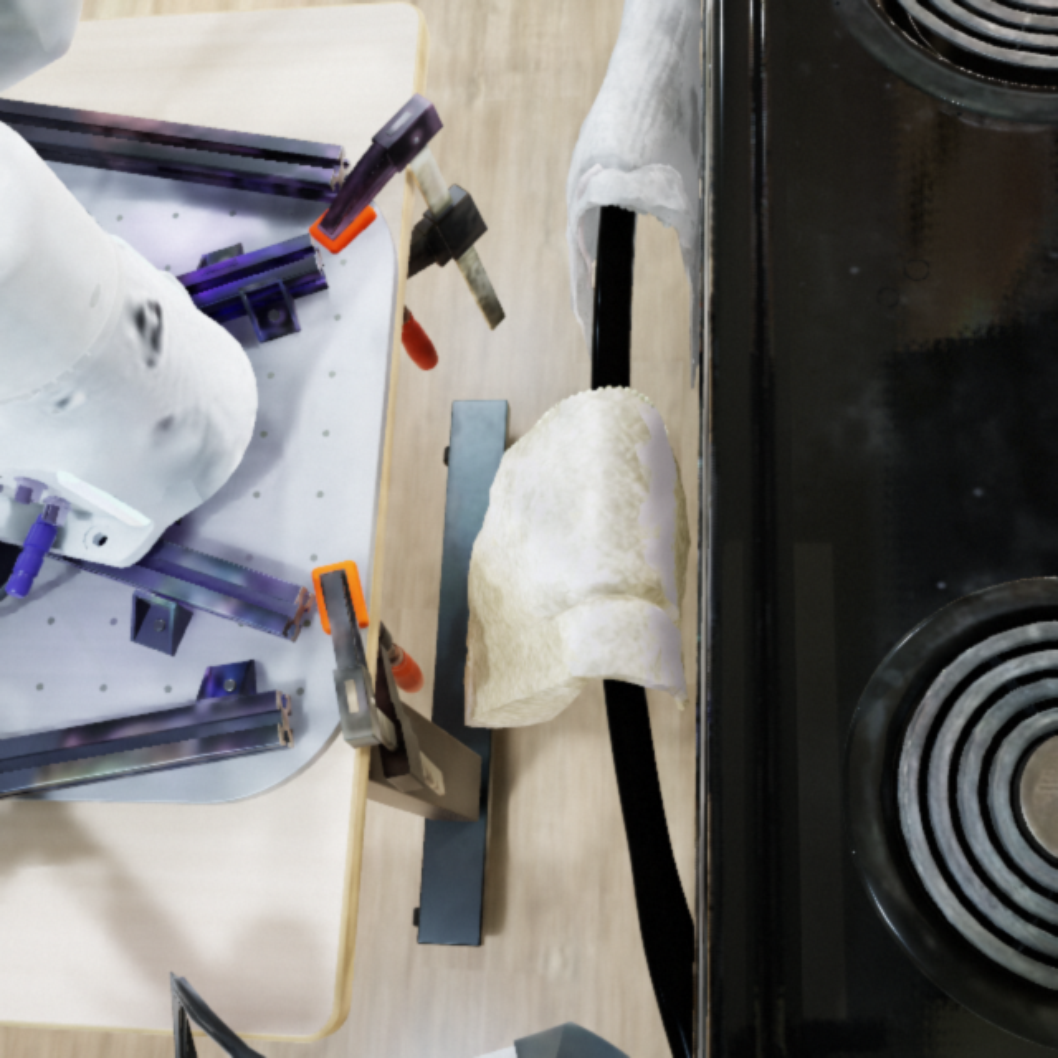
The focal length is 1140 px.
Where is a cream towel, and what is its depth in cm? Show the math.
Pixel: (619, 589)
Edges: (576, 697), (580, 392)
Size in the image = √((580 - 576)² + (697 - 392)²) = 305 px
Actual size ≈ 16.3 cm
Depth = focal length × actual size / size in the image = 1140 × 16.3 / 305 = 60.9 cm
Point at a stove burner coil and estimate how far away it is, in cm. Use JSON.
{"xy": [1040, 23], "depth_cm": 56.7}
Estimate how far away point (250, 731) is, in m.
0.628
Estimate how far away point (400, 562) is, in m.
1.510
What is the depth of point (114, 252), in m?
0.549
